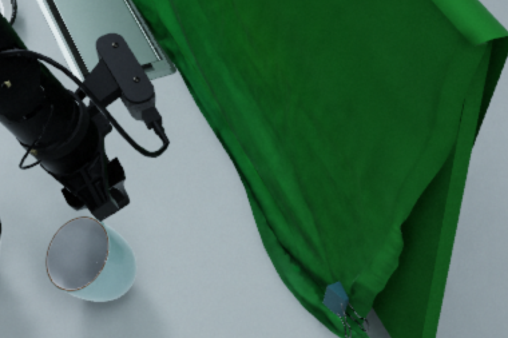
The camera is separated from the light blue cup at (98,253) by 99.1 cm.
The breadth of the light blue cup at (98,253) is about 8.8 cm.
